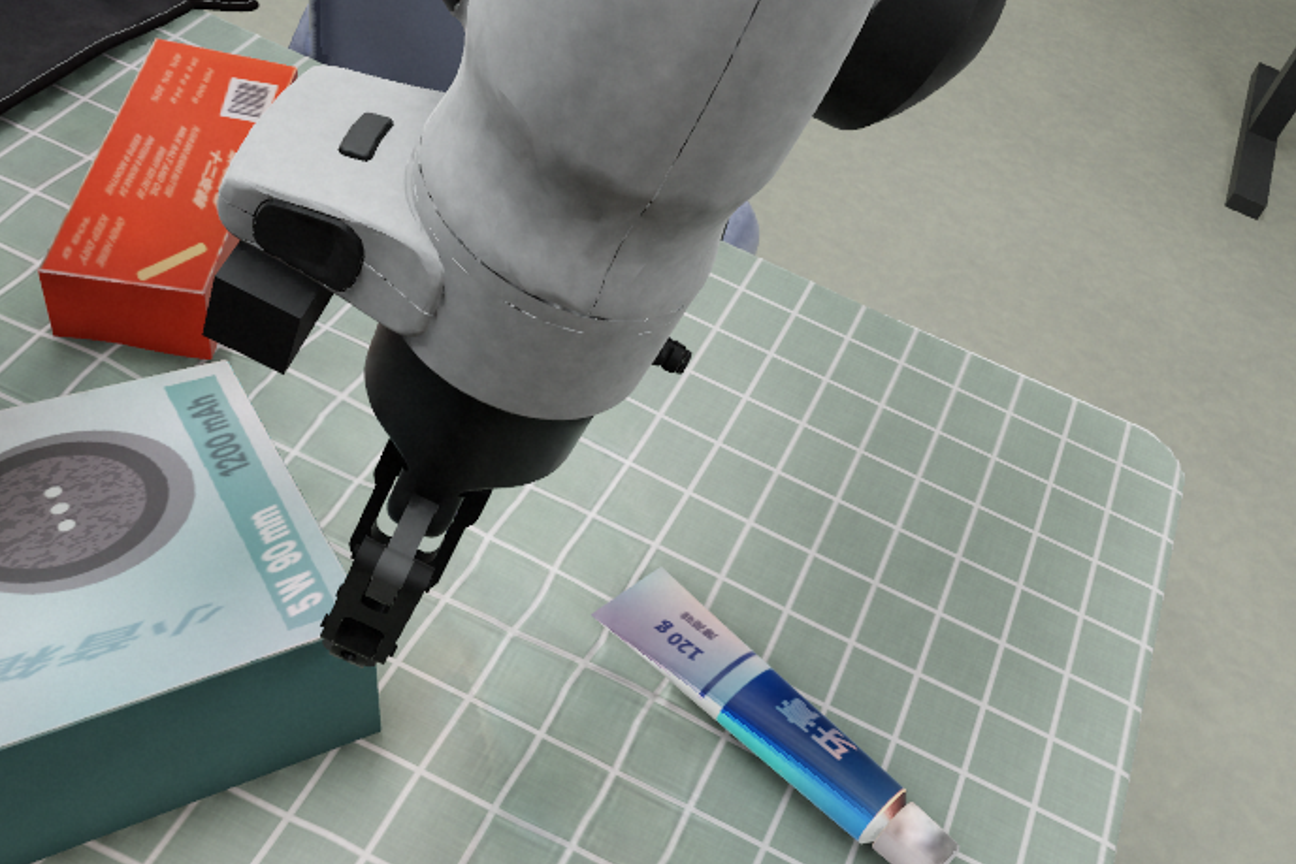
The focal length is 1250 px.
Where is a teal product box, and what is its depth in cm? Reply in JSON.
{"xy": [25, 635], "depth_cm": 47.9}
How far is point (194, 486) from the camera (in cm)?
53.7
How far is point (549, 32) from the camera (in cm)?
27.5
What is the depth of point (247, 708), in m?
0.519
